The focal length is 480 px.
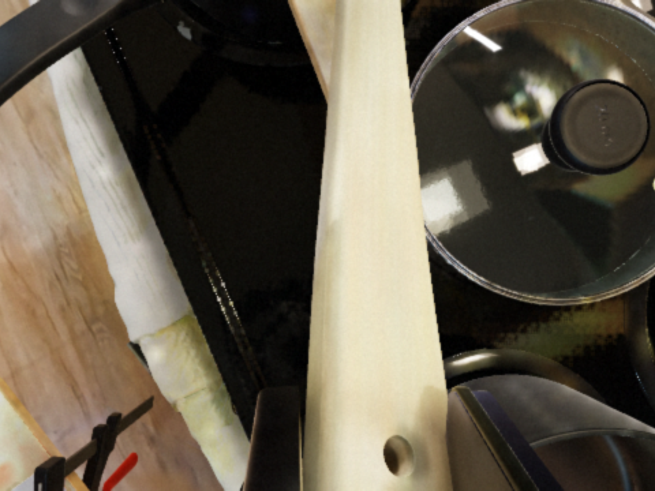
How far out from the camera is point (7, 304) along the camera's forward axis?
4.039 ft

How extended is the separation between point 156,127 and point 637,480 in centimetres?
40.6

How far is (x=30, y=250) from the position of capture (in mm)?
1236

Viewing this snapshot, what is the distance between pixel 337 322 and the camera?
7.9cm

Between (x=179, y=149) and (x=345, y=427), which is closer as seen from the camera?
(x=345, y=427)

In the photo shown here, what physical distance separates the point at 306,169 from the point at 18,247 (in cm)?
120.0

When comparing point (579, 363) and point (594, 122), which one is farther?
point (579, 363)

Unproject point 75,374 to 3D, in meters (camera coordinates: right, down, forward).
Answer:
(-0.662, 0.339, 1.231)

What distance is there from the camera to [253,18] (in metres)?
0.30

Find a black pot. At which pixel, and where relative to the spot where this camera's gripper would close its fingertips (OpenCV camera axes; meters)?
(32,55), offset (-0.160, -0.130, 0.161)

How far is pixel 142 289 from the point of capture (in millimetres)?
398

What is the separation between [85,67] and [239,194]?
0.21 metres

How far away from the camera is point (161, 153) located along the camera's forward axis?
343mm

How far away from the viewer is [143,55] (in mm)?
347

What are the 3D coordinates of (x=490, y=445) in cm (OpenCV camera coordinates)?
(2.0, 2.5, 6.1)

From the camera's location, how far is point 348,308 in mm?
82

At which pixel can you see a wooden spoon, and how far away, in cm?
[405,407], 7.8 cm

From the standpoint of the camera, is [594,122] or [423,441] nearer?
[423,441]

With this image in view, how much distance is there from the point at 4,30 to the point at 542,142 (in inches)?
12.02
